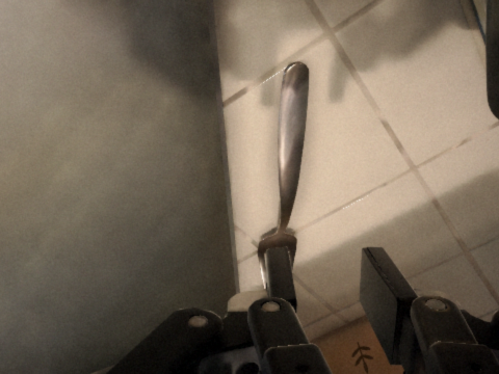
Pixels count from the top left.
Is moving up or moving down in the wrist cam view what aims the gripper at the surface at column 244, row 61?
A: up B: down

A

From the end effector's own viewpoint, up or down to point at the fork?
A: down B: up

B

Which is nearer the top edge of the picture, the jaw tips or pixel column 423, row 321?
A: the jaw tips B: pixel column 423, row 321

A

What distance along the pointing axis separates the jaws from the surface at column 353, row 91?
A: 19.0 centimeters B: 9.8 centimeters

B

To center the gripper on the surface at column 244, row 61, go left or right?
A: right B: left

B

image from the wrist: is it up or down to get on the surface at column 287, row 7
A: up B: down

A

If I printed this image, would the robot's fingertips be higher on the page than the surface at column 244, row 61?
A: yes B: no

B

